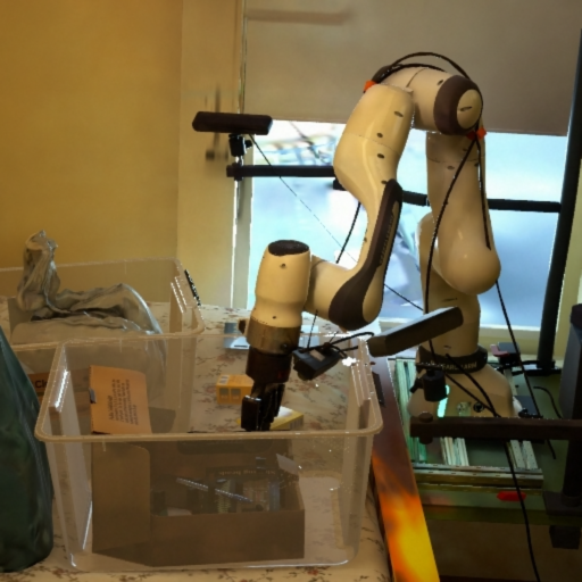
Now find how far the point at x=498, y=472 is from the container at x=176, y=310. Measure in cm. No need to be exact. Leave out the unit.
68
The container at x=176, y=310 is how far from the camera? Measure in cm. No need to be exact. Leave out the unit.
290
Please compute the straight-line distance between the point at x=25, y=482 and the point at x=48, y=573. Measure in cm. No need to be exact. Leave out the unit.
15
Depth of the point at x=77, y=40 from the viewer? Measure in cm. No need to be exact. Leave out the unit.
339
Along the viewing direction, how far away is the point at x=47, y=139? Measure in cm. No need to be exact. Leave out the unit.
348
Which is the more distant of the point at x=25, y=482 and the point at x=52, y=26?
point at x=52, y=26
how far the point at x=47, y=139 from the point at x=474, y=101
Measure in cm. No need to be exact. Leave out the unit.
125
